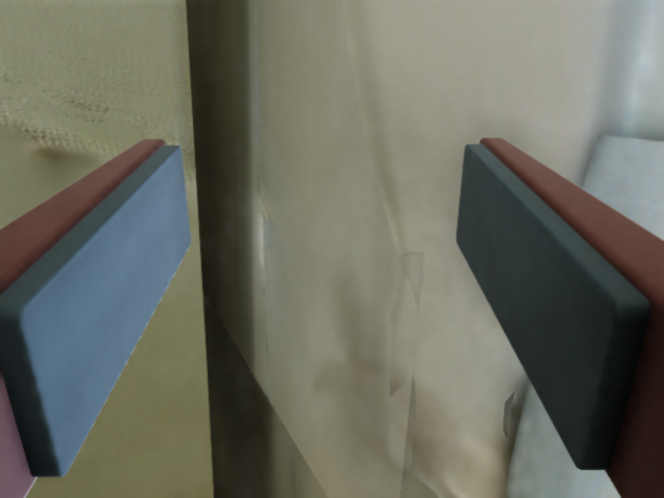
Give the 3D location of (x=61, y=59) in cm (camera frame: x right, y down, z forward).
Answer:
(-9.9, -7.0, 20.9)

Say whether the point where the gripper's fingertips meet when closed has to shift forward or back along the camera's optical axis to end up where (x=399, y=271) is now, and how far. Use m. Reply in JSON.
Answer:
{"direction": "forward", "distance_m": 0.060}

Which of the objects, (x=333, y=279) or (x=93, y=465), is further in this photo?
(x=93, y=465)

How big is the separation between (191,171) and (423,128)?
134mm

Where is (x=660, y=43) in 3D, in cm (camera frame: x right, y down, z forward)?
(6.9, -4.3, 11.9)

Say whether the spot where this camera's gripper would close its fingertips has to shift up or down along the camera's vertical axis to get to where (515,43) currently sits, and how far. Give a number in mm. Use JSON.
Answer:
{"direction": "up", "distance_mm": 32}

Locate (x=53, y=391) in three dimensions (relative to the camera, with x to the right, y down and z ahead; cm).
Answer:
(-2.6, 1.4, 5.4)

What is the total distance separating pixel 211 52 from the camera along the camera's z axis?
13.28 inches

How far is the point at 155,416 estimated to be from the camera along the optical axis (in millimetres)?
272

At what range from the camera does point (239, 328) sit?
1.151ft

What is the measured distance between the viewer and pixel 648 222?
120 mm

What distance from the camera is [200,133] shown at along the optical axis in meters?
0.386

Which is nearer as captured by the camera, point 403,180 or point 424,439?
point 403,180

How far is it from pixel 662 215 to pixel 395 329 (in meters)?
0.079

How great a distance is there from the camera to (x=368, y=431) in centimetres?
20.1

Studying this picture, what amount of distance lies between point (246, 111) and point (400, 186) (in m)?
0.160

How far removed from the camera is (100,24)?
211mm

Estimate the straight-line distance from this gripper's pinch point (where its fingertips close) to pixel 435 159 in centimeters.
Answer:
4.2

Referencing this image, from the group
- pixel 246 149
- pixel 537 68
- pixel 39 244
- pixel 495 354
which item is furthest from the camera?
pixel 246 149

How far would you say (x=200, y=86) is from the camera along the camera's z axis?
1.216 feet

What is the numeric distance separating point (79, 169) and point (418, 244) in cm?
14.3

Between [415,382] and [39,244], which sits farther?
[415,382]

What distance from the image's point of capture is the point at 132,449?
272 mm

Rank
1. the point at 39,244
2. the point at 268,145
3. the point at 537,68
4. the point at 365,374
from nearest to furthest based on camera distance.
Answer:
the point at 39,244
the point at 537,68
the point at 365,374
the point at 268,145

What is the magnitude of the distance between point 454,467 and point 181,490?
18.1cm

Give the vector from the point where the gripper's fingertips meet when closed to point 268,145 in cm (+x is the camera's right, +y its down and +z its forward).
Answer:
(-2.8, -3.7, 15.4)

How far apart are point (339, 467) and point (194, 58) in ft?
0.910
